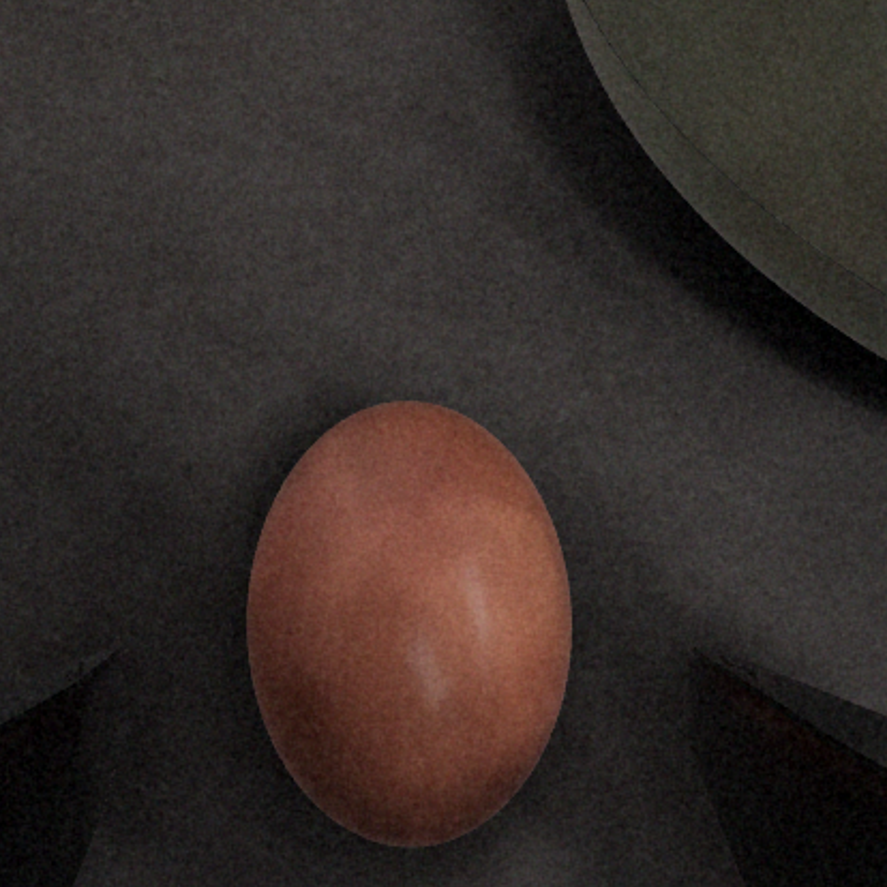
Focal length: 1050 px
**Question:** What would you say the width of the brown egg is? Tell me briefly.
**Answer:** I'd say 4 centimeters.

**Question:** What's the z-distance of the brown egg from the camera? Tell me briefly.
**Answer:** Depth: 12 centimeters.

